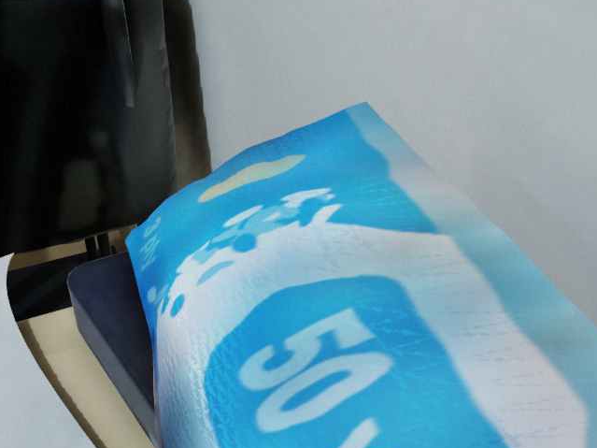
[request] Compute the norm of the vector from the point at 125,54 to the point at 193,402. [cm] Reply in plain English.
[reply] They're about 50.9 centimetres apart.
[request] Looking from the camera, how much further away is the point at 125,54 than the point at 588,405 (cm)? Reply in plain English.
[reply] Depth difference is 48.3 centimetres.
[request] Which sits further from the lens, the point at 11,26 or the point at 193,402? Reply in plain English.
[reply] It would be the point at 11,26.
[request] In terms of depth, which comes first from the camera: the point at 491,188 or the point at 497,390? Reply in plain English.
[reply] It looks like the point at 497,390 is nearer.
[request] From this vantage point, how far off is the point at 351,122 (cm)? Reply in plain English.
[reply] I'd say 32.4 centimetres.
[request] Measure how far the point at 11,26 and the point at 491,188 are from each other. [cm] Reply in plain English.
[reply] Roughly 43.5 centimetres.
